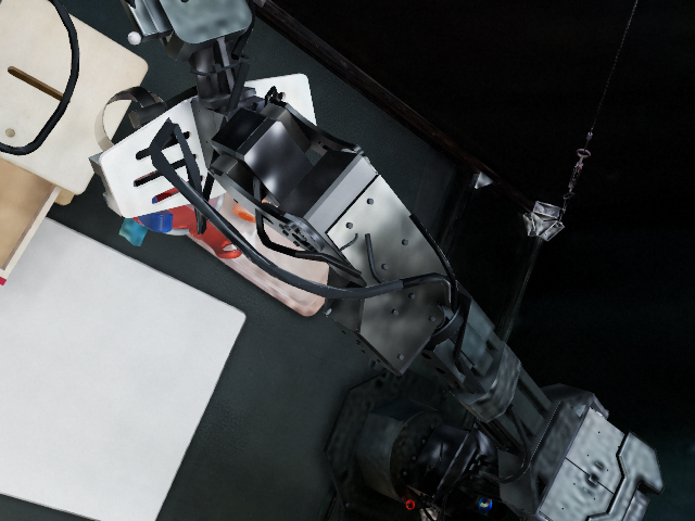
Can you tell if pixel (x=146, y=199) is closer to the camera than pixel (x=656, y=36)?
Yes.
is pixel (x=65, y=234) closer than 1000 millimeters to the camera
Yes.
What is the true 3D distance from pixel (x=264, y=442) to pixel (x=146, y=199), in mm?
Looks like 498 millimeters.
